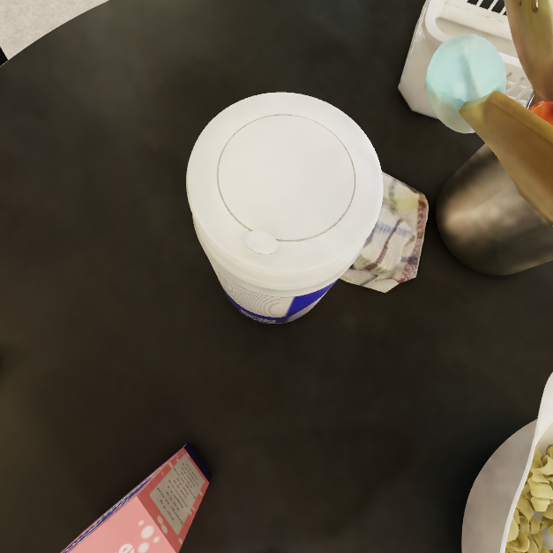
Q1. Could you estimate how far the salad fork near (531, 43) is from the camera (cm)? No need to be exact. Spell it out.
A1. twenty-four centimetres

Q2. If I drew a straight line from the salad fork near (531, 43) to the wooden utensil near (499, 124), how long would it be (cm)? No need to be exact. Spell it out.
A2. eight centimetres

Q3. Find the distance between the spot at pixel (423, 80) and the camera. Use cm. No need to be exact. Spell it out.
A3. forty-one centimetres

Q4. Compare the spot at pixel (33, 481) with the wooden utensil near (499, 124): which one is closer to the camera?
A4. the wooden utensil near (499, 124)

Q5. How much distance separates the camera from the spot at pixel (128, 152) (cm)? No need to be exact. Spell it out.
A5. forty-three centimetres

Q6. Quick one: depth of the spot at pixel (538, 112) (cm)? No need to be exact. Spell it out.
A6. twenty-five centimetres

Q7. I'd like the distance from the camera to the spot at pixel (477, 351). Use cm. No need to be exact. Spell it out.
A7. forty centimetres

